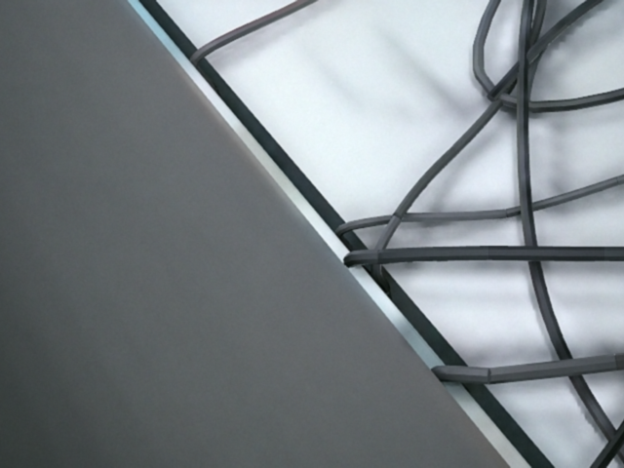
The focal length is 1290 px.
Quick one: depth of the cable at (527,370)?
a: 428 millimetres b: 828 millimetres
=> a
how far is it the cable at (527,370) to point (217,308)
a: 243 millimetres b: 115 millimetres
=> b
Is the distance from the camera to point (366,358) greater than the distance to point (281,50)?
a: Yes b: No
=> b
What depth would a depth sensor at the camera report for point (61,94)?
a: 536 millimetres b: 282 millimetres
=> a
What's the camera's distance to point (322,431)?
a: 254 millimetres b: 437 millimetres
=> b
